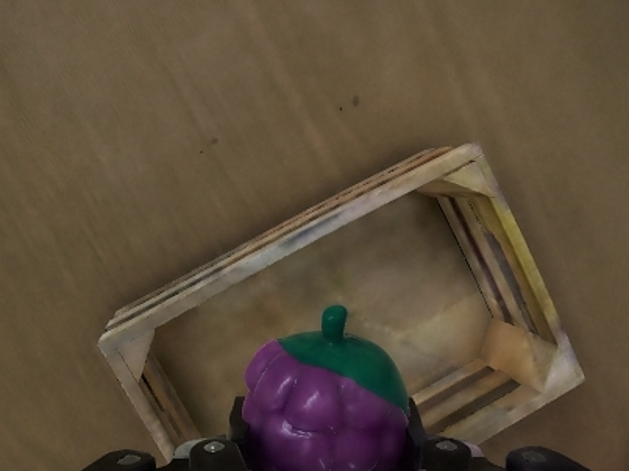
how far between the surface at x=461, y=61 and the surface at x=439, y=95 Answer: ~2.0 centimeters
how far between the surface at x=17, y=77 and the surface at x=401, y=142 Answer: ~17.3 centimeters
how far between the surface at x=163, y=169 and the surface at x=250, y=418 Answer: ~14.0 centimeters
